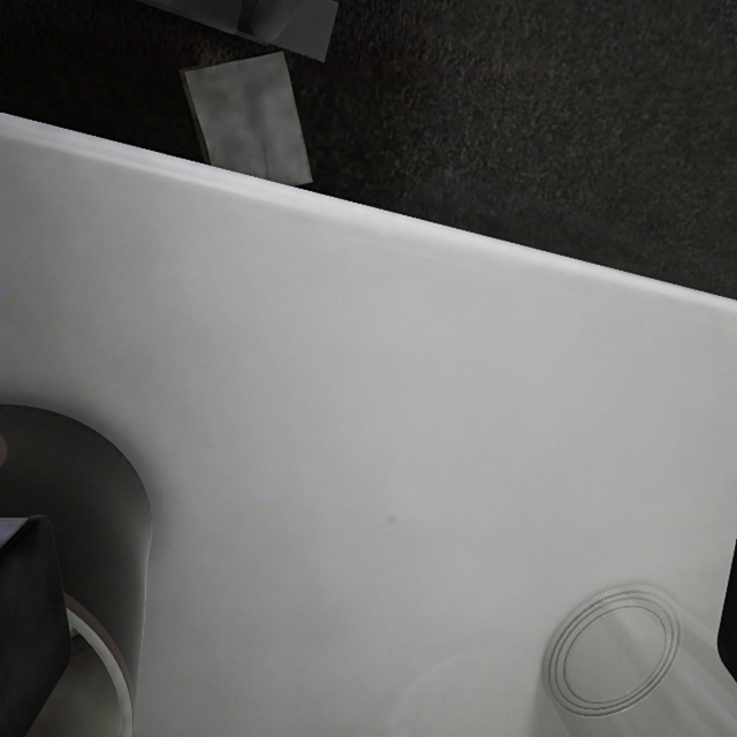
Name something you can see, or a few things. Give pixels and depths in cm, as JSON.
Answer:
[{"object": "pale rectangular sheet", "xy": [270, 134], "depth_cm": 103.3}]

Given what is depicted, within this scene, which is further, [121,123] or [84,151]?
[121,123]

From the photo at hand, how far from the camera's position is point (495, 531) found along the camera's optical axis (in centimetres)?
26.9

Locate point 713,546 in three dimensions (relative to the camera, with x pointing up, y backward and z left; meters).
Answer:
(-0.081, -0.301, -0.156)

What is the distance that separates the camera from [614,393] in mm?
263

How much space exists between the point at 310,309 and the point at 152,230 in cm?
5.5

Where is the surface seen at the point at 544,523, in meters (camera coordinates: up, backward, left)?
(-0.064, -0.274, -0.072)

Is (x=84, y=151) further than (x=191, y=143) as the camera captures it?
No

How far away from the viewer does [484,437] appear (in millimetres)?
254

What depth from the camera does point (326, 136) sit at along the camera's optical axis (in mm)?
1067

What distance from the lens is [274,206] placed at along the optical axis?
8.28 inches

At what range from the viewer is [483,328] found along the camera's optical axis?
241mm

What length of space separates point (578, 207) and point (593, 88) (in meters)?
0.20

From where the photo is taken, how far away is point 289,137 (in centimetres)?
104.9

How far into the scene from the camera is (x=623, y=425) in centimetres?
26.9

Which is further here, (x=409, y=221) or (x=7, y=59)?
(x=7, y=59)

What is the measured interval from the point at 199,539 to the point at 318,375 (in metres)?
0.07

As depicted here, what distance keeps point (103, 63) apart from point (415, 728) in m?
0.99
